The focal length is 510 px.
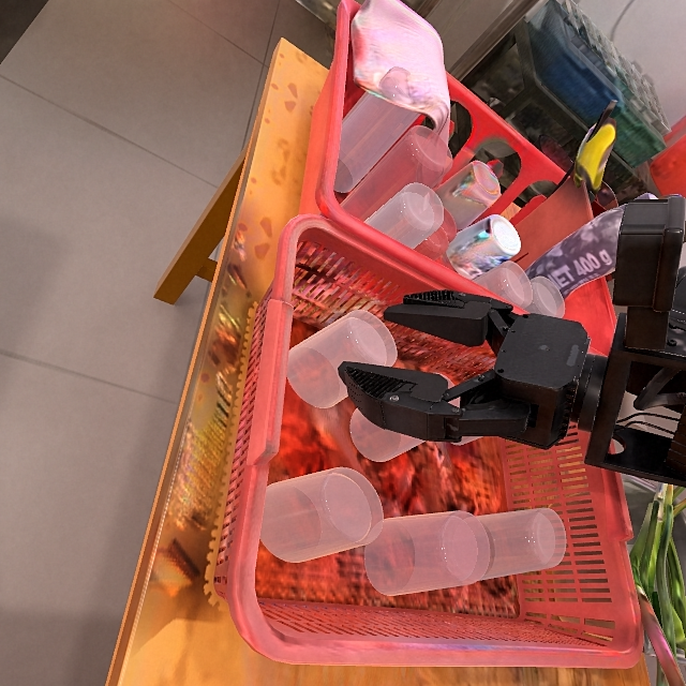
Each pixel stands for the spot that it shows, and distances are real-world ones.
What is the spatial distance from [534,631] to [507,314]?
0.919 feet

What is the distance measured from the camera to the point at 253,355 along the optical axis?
427 mm

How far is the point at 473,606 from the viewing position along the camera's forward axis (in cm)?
47.5

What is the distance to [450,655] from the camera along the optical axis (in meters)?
0.315

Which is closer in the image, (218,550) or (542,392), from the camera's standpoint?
(542,392)

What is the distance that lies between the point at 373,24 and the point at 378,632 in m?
0.582

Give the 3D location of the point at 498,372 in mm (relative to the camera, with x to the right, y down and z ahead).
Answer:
(100, 19, 324)

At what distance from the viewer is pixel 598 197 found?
0.720m

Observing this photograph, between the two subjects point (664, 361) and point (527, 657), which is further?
point (527, 657)

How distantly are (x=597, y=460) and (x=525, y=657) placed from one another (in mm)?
147

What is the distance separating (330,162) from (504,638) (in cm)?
40.1

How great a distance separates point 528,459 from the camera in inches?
22.19

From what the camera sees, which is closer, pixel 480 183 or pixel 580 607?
pixel 580 607

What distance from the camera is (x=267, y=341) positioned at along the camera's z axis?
32.7 centimetres

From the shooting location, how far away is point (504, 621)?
48.3 cm

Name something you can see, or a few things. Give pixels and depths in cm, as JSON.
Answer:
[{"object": "red plastic basket", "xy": [452, 629], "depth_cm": 37.8}, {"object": "cloth", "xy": [396, 35], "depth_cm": 54.9}, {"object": "translucent cup", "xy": [435, 562], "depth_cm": 37.0}]

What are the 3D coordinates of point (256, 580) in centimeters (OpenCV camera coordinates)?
(-6.3, 17.3, 36.8)

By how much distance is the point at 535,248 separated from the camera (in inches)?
27.93
